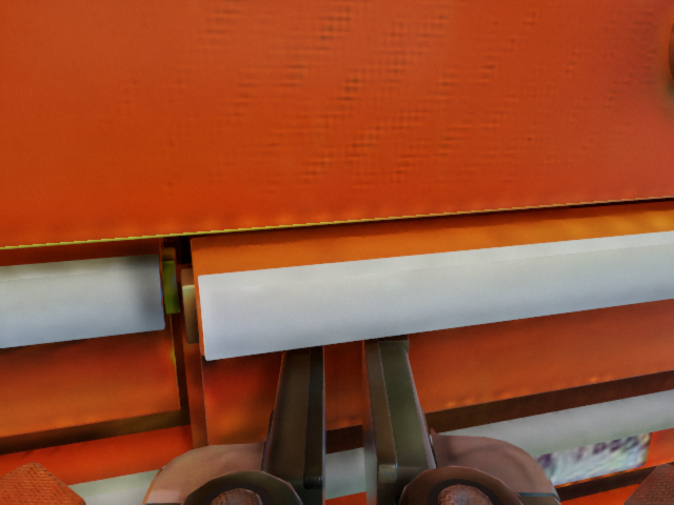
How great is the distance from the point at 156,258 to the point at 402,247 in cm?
3.9

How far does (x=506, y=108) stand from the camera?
8.4 centimetres

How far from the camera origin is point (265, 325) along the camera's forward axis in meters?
0.077

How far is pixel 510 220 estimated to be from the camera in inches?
3.84

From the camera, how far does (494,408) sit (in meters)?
0.116

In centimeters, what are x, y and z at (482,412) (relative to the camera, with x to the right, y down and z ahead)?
(3.0, 3.4, 11.5)

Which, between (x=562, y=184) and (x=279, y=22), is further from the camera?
(x=562, y=184)

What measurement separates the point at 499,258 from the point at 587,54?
0.111 ft

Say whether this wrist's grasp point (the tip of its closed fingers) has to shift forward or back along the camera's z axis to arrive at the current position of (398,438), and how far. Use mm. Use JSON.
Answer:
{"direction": "back", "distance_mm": 33}

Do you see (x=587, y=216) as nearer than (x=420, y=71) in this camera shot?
No

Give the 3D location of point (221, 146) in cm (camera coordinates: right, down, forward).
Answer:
(-1.6, -1.4, 7.4)

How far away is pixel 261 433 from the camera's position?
0.100 m

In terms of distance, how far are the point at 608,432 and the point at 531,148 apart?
0.252ft

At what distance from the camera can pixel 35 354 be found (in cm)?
9.9

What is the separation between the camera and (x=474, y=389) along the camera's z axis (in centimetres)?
11.1

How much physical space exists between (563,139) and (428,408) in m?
0.056

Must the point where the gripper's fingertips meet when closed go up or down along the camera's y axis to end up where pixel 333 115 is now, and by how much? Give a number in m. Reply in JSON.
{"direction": "up", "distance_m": 0.041}

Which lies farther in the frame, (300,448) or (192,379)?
(192,379)

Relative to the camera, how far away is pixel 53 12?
0.064m

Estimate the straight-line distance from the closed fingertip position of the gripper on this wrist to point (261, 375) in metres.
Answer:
0.015

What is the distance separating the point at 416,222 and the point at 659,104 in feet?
0.145

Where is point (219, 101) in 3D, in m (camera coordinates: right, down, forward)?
(-0.015, -0.020, 0.072)

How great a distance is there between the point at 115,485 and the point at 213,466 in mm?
49

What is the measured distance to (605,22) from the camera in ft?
0.275

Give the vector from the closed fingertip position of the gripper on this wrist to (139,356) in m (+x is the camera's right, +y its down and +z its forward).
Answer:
(-0.039, -0.002, 0.008)
